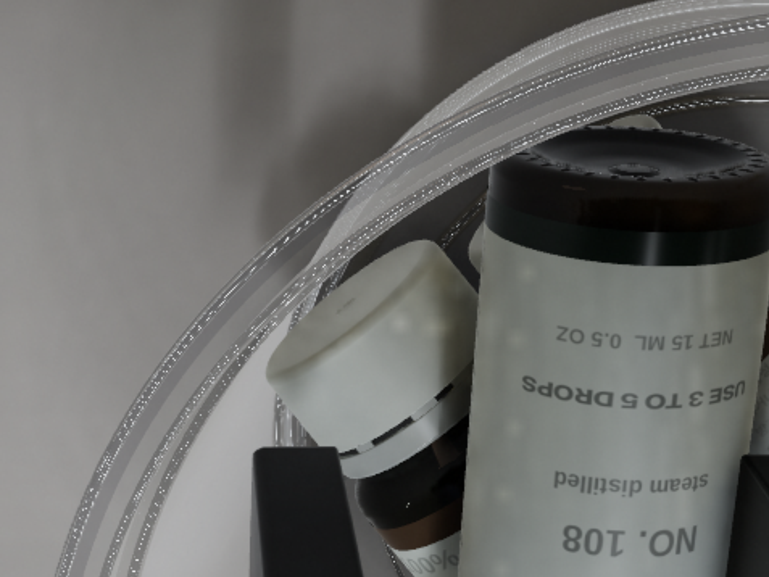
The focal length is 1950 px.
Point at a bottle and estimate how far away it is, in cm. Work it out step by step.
Position in the image: (616, 453)
Endpoints: (462, 506), (730, 539)
Size in pixels = sqrt((730 - 462)^2 + (539 - 506)^2) = 270 px
True size ≈ 2.3 cm
Distance from the camera = focal length * true size / size in pixels = 1950 * 2.3 / 270 = 16.6 cm
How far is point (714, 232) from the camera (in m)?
0.15
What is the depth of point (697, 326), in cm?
15.5
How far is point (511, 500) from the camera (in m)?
0.17
